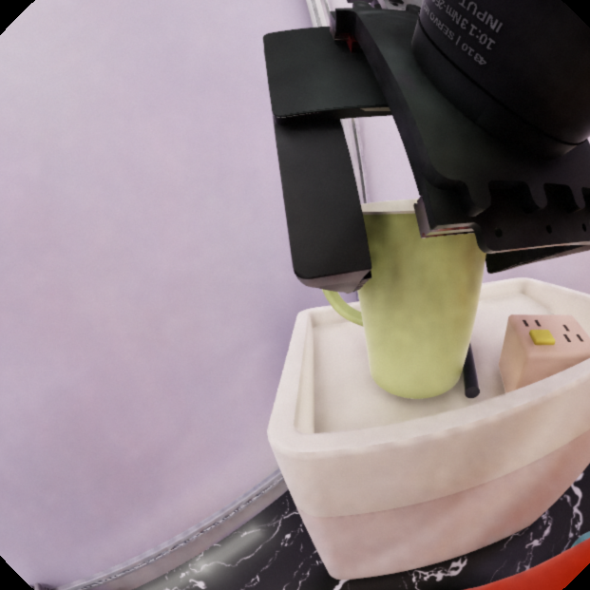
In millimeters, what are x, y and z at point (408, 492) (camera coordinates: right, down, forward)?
(48, 85, 88)

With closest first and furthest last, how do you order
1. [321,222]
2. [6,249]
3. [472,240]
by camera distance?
[321,222], [472,240], [6,249]

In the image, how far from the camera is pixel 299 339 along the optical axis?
0.606 ft

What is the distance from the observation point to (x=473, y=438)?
7.5cm

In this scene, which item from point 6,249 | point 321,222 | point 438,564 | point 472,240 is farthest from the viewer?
point 438,564

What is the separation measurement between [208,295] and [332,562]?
0.28 m

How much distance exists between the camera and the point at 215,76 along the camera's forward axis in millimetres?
220

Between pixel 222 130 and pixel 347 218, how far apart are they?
248mm

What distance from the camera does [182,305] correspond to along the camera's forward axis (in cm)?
25.3

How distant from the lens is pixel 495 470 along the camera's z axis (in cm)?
8.5

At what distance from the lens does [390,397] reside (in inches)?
6.14

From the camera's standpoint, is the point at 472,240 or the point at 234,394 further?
the point at 234,394

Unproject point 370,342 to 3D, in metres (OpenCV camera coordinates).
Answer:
(0.045, 0.028, 0.157)

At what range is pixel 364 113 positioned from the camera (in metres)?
0.07

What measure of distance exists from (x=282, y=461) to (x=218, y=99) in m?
0.32

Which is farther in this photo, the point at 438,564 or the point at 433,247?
the point at 438,564

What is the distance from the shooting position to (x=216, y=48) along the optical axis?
0.21 meters

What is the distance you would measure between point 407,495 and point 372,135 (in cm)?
41.5

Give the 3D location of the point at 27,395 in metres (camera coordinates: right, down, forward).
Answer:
(-0.243, 0.091, 0.149)

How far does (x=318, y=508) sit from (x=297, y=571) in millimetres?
244

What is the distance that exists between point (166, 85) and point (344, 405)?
318 millimetres

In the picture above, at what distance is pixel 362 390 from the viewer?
6.60 inches

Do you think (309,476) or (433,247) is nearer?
(309,476)
